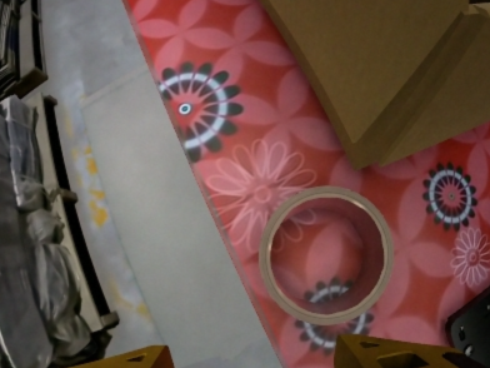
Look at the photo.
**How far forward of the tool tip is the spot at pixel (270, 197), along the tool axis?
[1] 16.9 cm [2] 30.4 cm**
[1]

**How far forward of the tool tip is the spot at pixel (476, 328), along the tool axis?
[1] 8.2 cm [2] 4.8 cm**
[1]

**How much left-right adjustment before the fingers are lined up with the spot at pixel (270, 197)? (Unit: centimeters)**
right by 2.0 cm

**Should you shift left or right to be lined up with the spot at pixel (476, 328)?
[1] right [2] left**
[1]

